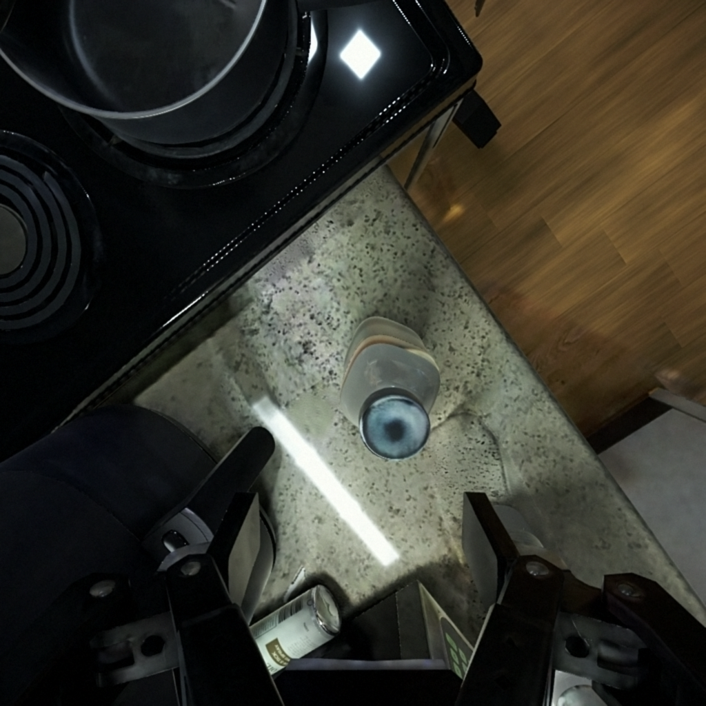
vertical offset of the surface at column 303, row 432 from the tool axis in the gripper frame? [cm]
7.6 cm down
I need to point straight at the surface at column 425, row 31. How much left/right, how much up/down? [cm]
5.3 cm to the right, then 27.2 cm up
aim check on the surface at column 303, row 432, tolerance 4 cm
no
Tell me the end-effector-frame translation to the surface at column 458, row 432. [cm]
10.7 cm to the right, then 7.4 cm down, then 28.5 cm forward
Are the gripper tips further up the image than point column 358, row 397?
no
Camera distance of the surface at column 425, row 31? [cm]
roughly 33.3 cm
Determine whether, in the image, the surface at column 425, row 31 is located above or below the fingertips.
above
